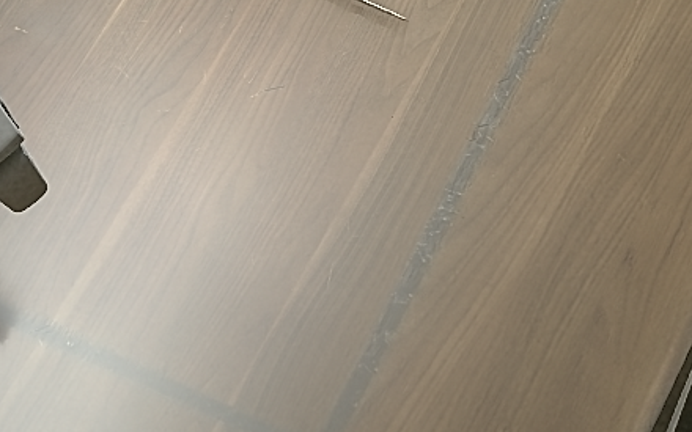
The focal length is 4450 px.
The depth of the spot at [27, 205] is 3.91m.
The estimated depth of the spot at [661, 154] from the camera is 4.25m.
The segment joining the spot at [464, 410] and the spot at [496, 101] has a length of 0.38m.
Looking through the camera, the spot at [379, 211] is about 4.13m away.
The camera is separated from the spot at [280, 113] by 4.18m.
